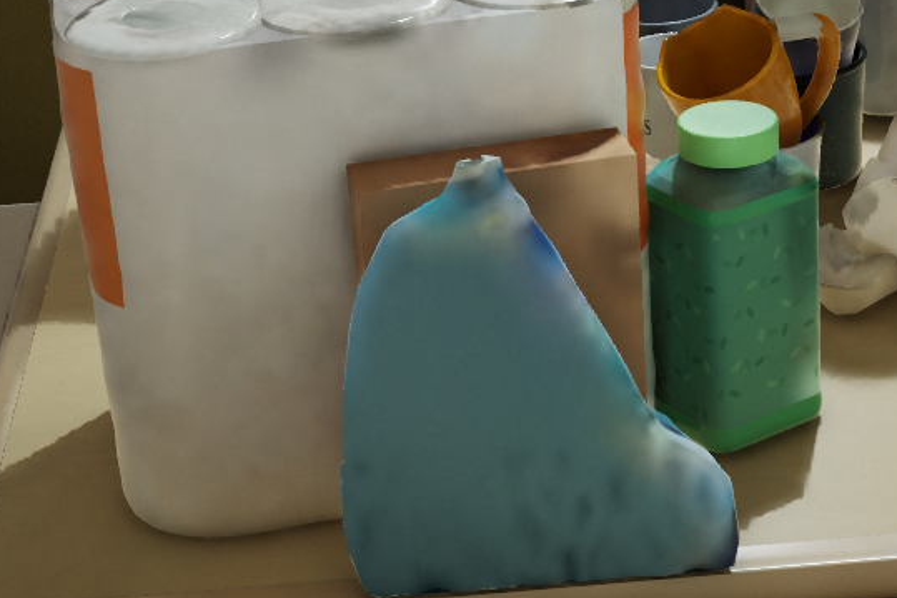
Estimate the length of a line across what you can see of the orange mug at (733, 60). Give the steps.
Actual span ≈ 11.9 cm
Endpoints: (662, 39), (830, 89)
Span in the image = √((830 - 662)² + (89 - 39)²) = 175 px
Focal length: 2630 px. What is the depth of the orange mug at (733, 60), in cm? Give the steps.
Distance = focal length × actual span / span in the image = 2630 × 11.9 / 175 = 178.8 cm
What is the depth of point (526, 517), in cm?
140.9
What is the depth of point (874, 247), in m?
1.715
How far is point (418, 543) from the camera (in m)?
1.408
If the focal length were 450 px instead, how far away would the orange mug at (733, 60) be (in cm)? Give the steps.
Distance = focal length × actual span / span in the image = 450 × 11.9 / 175 = 30.6 cm
